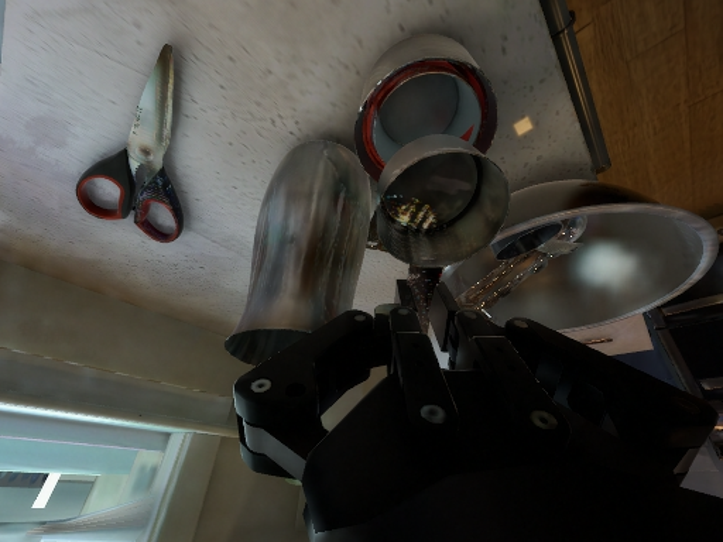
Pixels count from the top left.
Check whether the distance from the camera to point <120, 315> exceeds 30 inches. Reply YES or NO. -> NO.
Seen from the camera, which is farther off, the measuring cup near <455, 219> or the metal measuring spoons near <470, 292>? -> The metal measuring spoons.
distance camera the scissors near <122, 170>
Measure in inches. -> 10.2 inches.
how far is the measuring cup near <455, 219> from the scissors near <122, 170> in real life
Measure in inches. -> 10.9 inches.
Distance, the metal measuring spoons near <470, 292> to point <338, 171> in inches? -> 6.6 inches.
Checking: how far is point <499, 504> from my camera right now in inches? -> 1.5 inches.
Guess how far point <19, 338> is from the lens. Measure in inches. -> 15.8 inches.
